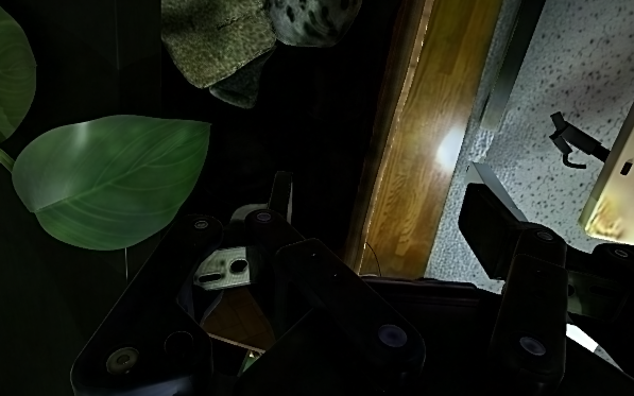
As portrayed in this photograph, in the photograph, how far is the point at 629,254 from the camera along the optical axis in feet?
0.374

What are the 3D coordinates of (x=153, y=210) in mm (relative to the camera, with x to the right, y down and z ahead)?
(-93, 7, 210)

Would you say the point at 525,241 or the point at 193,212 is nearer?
the point at 525,241

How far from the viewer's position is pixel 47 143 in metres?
0.151

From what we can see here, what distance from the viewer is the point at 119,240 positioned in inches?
8.24

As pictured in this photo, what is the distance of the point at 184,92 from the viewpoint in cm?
35.5

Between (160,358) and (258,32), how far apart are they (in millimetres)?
259

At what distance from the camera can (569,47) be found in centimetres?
138.1

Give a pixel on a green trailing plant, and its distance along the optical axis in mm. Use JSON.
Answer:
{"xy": [81, 186], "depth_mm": 172}

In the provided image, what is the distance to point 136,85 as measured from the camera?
18.7 cm

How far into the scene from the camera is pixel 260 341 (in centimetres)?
30.5

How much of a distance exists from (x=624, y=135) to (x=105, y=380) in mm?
724

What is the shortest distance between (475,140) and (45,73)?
1537mm

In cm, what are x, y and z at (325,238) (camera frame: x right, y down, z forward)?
(0.7, 3.7, 35.2)

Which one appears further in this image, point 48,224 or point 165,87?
point 165,87

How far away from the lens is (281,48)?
0.324 m

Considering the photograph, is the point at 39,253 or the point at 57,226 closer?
the point at 57,226

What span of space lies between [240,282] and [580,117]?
5.688 feet
